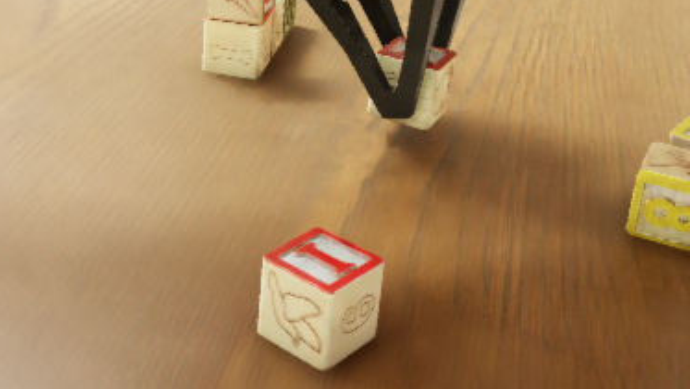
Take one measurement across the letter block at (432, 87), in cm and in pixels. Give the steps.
Real size ≈ 4.1 cm
Edges: (410, 125), (455, 52)
Apparent size = sqrt((455 - 410)^2 + (125 - 52)^2) = 86 px
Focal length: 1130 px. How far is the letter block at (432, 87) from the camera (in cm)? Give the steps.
Distance = focal length * real size / apparent size = 1130 * 4.1 / 86 = 53.9 cm
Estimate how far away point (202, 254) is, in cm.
42.9
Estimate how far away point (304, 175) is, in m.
0.492
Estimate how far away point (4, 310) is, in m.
0.390
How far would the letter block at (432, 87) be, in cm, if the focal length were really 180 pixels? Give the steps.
Distance = focal length * real size / apparent size = 180 * 4.1 / 86 = 8.6 cm
